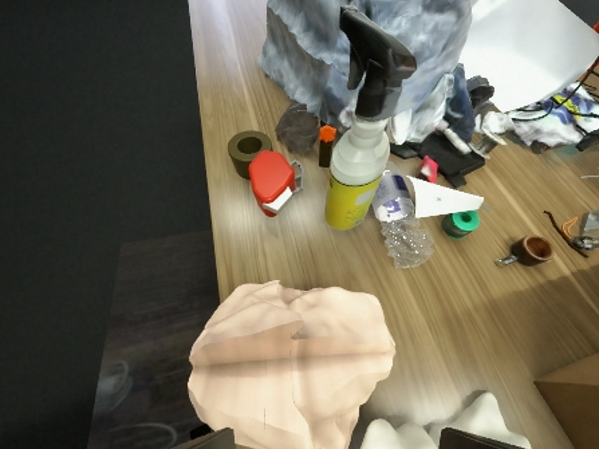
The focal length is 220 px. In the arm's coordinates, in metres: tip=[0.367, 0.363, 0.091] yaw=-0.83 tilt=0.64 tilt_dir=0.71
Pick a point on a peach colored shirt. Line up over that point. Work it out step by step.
Peach colored shirt: at (240, 345)
Where the gripper would land: (320, 387)
Error right in the image ≈ -0.071 m
Error up in the image ≈ 0.035 m
Image right, in the arm's axes = (cos(yaw), sin(yaw)) = (cos(-0.83), sin(-0.83)) = (0.675, -0.738)
Image up, in the arm's axes = (-sin(yaw), cos(yaw)) = (0.738, 0.675)
Move = error right * image right + error up * image up = -0.071 * (0.675, -0.738) + 0.035 * (0.738, 0.675) = (-0.022, 0.076) m
Target = tip + move = (0.367, 0.363) + (-0.022, 0.076) = (0.345, 0.439) m
Length of the move = sqrt((-0.022)^2 + 0.076^2) = 0.079 m
Lined up before the move (within 0.02 m)? 0.079 >= 0.02, so no
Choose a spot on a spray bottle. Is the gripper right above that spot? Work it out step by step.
Spray bottle: at (354, 199)
Where the gripper would land: (320, 387)
Error right in the image ≈ 0.052 m
Error up in the image ≈ 0.221 m
Image right, in the arm's axes = (cos(yaw), sin(yaw)) = (cos(-0.83), sin(-0.83)) = (0.675, -0.738)
Image up, in the arm's axes = (-sin(yaw), cos(yaw)) = (0.738, 0.675)
Move = error right * image right + error up * image up = 0.052 * (0.675, -0.738) + 0.221 * (0.738, 0.675) = (0.198, 0.111) m
Target = tip + move = (0.367, 0.363) + (0.198, 0.111) = (0.565, 0.474) m
Length of the move = sqrt(0.198^2 + 0.111^2) = 0.227 m
Lined up (within 0.02 m)? 0.227 >= 0.02, so no
